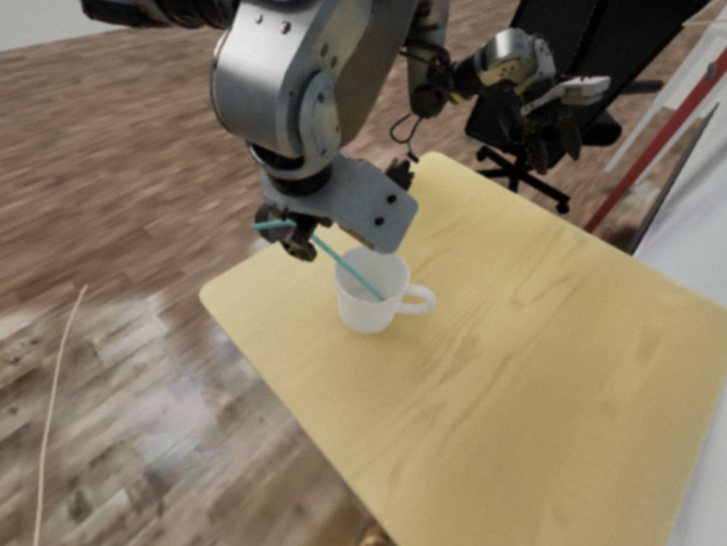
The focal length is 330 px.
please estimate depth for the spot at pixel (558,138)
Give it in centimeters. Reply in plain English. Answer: It's about 149.2 centimeters away.
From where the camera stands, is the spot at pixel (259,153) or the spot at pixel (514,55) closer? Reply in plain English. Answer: The spot at pixel (259,153) is the nearer one.
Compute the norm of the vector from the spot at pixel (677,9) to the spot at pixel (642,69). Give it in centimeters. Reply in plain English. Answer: It comes to 15.7 centimeters.
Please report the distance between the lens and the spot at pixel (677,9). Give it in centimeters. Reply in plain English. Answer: I'd say 109.7 centimeters.
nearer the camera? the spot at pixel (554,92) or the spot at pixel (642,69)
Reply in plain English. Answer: Closer: the spot at pixel (554,92)
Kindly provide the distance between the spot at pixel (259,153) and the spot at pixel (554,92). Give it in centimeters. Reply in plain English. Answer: approx 51.8 centimeters
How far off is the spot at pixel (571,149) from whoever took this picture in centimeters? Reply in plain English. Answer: The depth is 60.8 centimeters.
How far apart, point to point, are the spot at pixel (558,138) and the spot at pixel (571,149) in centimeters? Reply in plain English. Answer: Close to 106.3 centimeters.
